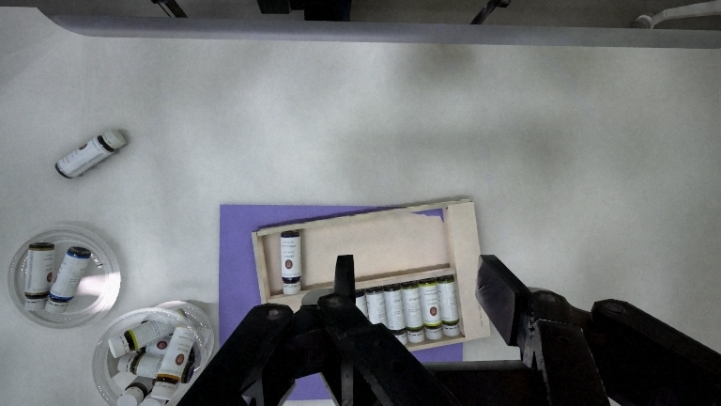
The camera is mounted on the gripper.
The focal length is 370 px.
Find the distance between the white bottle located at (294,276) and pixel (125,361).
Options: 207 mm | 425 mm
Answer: 207 mm
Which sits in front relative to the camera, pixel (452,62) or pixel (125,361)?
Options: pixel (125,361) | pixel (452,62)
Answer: pixel (125,361)
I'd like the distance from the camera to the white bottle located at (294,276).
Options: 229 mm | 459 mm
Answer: 459 mm
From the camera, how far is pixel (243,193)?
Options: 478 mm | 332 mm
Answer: 478 mm
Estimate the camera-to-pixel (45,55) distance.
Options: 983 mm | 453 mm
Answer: 453 mm
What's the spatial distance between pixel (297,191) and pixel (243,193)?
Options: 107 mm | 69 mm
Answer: 69 mm
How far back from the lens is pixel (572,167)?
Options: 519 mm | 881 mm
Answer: 519 mm
